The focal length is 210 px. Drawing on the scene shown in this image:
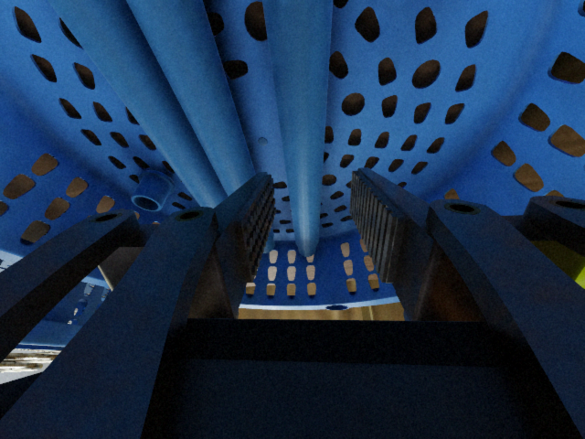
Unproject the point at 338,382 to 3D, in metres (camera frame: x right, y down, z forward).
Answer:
(0.004, 0.015, 0.020)

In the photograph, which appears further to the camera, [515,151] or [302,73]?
[515,151]

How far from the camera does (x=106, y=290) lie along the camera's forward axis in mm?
257

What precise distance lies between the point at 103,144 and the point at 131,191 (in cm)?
4.3

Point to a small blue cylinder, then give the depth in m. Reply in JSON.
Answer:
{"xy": [145, 195], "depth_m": 0.128}

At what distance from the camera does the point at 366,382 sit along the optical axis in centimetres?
2.0

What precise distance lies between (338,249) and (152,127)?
164 mm

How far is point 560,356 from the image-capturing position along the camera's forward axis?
0.017 m

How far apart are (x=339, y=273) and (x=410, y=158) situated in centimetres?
10.9

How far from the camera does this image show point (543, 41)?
3.07 inches

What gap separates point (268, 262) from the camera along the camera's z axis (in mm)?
209

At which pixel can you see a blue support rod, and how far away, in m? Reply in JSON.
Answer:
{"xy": [303, 127], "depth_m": 0.089}

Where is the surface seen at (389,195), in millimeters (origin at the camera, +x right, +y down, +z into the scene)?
(30, -7, 65)

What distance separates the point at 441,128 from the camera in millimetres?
110

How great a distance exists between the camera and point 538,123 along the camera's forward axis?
110 mm

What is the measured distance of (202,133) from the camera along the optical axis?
0.303 feet

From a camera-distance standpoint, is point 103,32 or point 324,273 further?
point 324,273

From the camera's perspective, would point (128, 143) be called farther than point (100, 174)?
No

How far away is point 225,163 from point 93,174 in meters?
0.106
